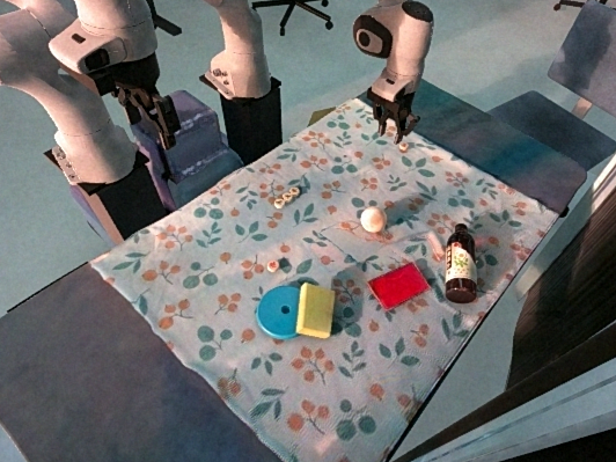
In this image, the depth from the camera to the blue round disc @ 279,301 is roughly 840 mm.
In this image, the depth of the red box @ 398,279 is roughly 876 mm.
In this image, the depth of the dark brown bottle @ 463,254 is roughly 857 mm.
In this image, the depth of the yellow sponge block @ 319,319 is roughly 792 mm.
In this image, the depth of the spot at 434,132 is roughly 1201 mm.
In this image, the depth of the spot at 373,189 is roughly 1053 mm.
